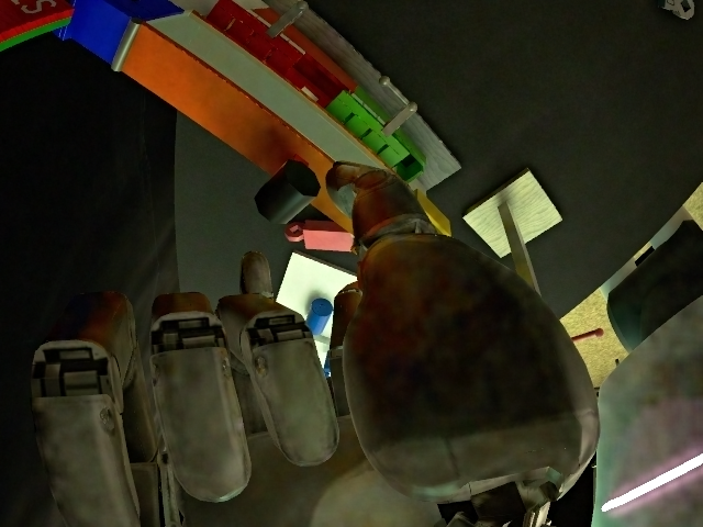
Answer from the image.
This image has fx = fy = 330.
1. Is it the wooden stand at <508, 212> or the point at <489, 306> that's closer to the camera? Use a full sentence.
Of the wooden stand at <508, 212> and the point at <489, 306>, the lower depth value goes to the point at <489, 306>.
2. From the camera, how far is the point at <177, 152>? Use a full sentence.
The z-distance from the camera to the point at <177, 152> is 0.341 meters.
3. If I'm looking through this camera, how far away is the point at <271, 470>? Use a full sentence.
The distance from the camera to the point at <271, 470> is 0.063 meters.
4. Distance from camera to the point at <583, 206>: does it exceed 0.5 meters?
no
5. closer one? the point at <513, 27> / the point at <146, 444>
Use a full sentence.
In the comparison between the point at <513, 27> and the point at <146, 444>, the closer to the camera is the point at <146, 444>.
